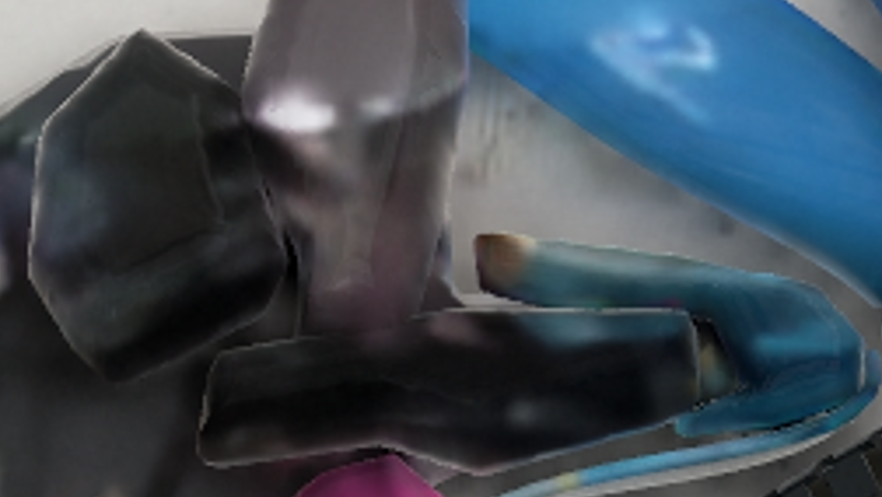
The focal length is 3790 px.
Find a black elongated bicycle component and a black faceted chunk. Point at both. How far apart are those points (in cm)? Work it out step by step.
Black elongated bicycle component: at (295, 407), depth ~ 92.0 cm
Black faceted chunk: at (127, 281), depth ~ 92.6 cm
Gap across the image ~ 5.1 cm
Depth gap = 92.6 - 92.0 = 0.6 cm
Straight-line distance = sqrt(gap across the image**2 + depth gap**2) = sqrt(5.1**2 + 0.6**2) = 5.1 cm
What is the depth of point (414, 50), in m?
0.94
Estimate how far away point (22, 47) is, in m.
1.03
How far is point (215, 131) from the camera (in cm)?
94.6
